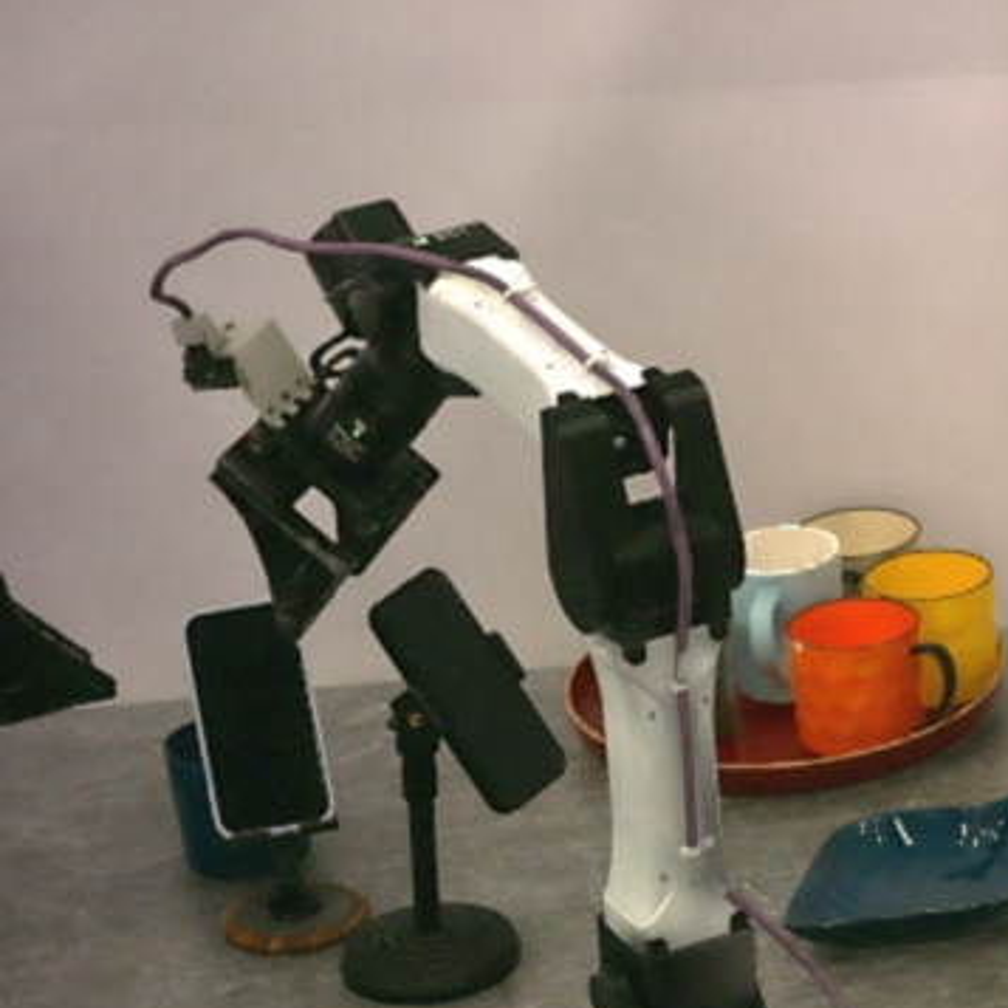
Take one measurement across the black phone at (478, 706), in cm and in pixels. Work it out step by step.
Physical size ~ 15.2 cm
Opposite edges: (398, 586), (537, 795)
Apparent size = sqrt((537 - 398)**2 + (795 - 586)**2) = 251 px
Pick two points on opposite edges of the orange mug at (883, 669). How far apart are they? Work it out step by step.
Physical size ~ 11.3 cm
Opposite edges: (791, 684), (953, 659)
Apparent size = sqrt((953 - 791)**2 + (684 - 659)**2) = 164 px
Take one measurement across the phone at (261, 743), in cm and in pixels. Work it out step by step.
Physical size ~ 15.2 cm
Opposite edges: (235, 604), (279, 835)
Apparent size = sqrt((279 - 235)**2 + (835 - 604)**2) = 235 px
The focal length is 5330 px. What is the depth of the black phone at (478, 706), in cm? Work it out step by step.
Depth = focal length * physical size / apparent size = 5330 * 15.2 / 251 = 322.8 cm
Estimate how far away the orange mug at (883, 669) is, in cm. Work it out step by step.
Depth = focal length * physical size / apparent size = 5330 * 11.3 / 164 = 367.3 cm
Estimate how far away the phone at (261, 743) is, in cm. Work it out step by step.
Depth = focal length * physical size / apparent size = 5330 * 15.2 / 235 = 344.7 cm
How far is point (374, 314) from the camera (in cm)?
301.7
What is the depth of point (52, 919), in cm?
341.6
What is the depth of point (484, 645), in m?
3.252
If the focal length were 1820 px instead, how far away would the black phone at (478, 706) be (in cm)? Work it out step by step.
Depth = focal length * physical size / apparent size = 1820 * 15.2 / 251 = 110.2 cm
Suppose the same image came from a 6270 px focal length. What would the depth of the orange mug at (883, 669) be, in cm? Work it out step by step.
Depth = focal length * physical size / apparent size = 6270 * 11.3 / 164 = 432.0 cm
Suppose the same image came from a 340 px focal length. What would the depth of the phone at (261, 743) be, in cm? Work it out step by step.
Depth = focal length * physical size / apparent size = 340 * 15.2 / 235 = 22.0 cm
